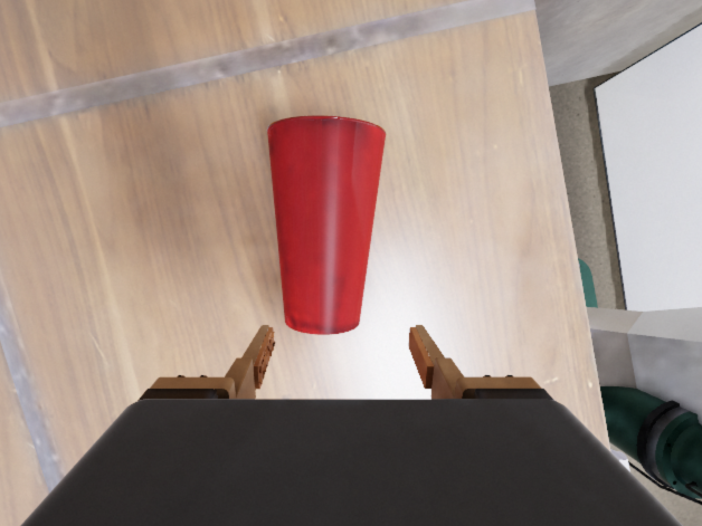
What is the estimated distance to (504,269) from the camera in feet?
0.916

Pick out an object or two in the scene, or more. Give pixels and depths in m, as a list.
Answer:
- red cup (333, 232): 0.197 m

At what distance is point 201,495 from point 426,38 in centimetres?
31.8

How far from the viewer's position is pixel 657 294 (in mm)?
1061

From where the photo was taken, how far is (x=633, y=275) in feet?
3.704

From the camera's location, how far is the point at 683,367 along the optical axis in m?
0.507

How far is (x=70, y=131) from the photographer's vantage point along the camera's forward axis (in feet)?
0.794

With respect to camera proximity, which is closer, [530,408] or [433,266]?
[530,408]

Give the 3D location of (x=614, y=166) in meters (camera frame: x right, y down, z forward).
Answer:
(0.878, -0.322, 1.114)

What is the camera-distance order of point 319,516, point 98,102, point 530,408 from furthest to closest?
point 98,102 → point 530,408 → point 319,516

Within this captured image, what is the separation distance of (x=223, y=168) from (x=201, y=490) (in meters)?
0.237

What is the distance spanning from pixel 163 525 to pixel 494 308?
0.893ft

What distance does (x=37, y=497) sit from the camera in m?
0.256

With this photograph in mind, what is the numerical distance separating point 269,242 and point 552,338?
25.8 cm

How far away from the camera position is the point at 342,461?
0.076 metres

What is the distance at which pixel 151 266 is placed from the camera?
25.3 cm

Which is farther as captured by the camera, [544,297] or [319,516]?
[544,297]

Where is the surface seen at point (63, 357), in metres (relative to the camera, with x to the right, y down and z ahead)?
(-0.238, 0.078, 0.251)
